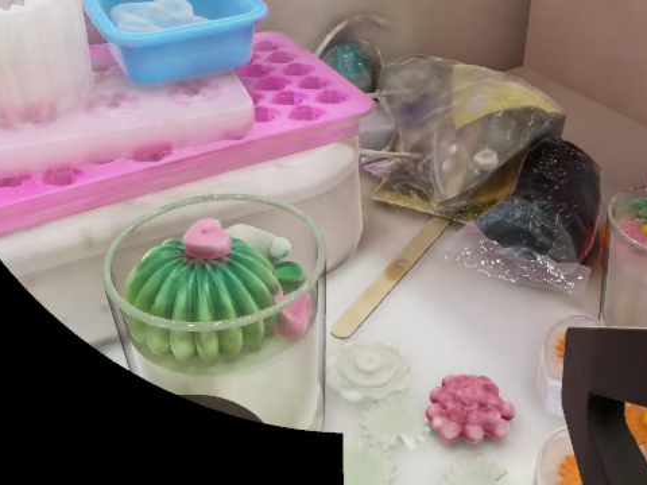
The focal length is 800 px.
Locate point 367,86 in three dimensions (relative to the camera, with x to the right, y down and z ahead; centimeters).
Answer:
(2.8, -10.0, 51.4)

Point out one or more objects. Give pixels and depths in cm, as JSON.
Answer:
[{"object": "translucent rectangular silicone mold", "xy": [88, 128], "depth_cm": 34.2}, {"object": "clear plastic pouch", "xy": [491, 127], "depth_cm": 44.5}]

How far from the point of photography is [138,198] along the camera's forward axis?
1.152 feet

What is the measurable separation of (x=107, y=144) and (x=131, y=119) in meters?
0.015

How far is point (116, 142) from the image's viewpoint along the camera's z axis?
1.134ft

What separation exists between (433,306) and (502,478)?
0.345 ft

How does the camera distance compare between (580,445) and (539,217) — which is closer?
(580,445)

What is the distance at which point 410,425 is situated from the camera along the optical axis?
330 millimetres

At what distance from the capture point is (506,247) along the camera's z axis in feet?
1.346

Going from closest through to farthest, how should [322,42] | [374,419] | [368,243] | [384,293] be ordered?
[374,419], [384,293], [368,243], [322,42]

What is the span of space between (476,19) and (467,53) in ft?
0.082

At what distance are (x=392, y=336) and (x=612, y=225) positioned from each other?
113 mm

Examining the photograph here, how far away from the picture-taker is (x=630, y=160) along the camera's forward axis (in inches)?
19.79

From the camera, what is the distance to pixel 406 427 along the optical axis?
12.98 inches

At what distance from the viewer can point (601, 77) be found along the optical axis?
55.9cm

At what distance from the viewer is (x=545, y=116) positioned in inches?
17.51

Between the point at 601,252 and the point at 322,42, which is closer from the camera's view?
the point at 601,252

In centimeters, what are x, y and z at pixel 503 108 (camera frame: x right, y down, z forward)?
(10.1, -7.5, 44.7)
